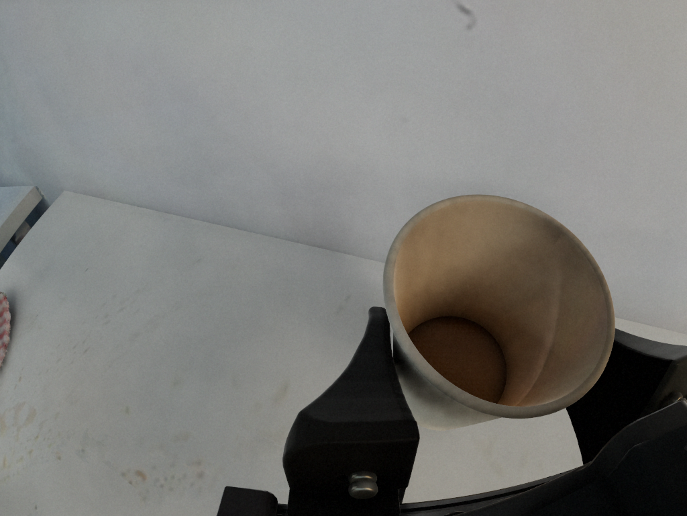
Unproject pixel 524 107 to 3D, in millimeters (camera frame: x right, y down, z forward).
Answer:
(92, -76, 136)

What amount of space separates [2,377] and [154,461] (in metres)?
0.221

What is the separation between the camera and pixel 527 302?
0.119 meters

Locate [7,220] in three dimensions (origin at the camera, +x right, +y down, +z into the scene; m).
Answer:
(-0.578, -0.065, 0.347)

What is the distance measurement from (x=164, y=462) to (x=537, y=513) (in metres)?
0.224

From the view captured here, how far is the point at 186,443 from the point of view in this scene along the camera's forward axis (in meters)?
0.176

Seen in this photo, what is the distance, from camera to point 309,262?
270 mm

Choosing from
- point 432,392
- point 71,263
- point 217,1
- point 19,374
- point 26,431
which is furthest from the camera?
point 71,263

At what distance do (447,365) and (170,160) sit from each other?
0.264m

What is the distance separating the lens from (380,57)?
14.3cm

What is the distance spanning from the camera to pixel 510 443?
0.171 meters

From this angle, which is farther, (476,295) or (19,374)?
(19,374)

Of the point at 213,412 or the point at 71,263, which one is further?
the point at 71,263

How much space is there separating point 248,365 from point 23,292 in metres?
0.314

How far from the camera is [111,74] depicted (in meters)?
0.189

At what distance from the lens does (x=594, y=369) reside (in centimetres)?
6.4

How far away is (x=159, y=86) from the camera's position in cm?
19.1

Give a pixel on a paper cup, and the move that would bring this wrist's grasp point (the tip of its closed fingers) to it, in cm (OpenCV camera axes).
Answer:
[487,273], offset (1.2, -1.9, 0.6)
